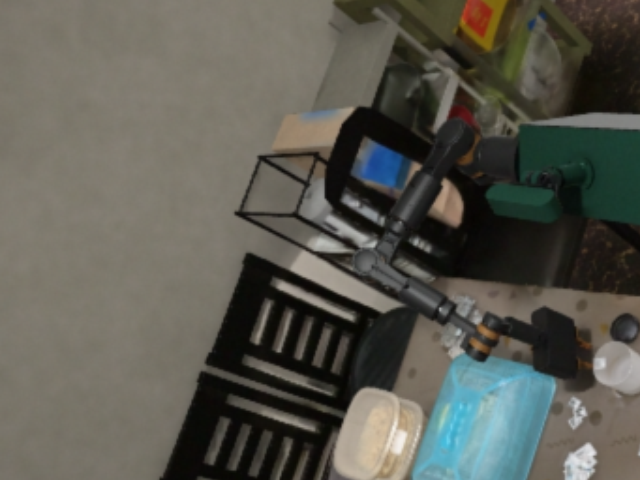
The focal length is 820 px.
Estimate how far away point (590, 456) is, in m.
1.824
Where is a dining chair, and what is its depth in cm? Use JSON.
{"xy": [258, 285], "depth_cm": 265.4}
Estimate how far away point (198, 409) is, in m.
2.552
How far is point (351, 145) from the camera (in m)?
2.331
